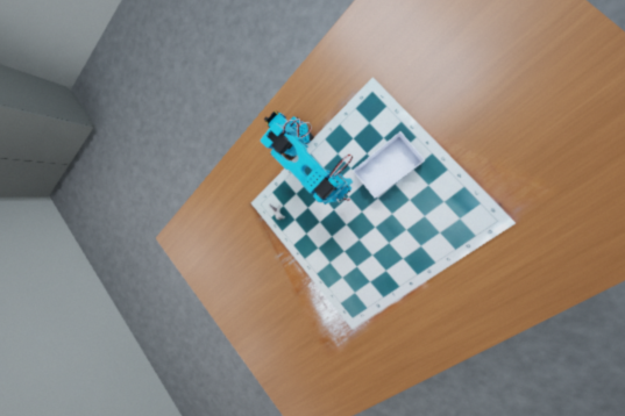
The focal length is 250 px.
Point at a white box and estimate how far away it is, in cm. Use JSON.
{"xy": [390, 158], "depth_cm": 67.3}
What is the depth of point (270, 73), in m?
1.524
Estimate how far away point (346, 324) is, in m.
0.771
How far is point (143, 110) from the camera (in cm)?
188.8
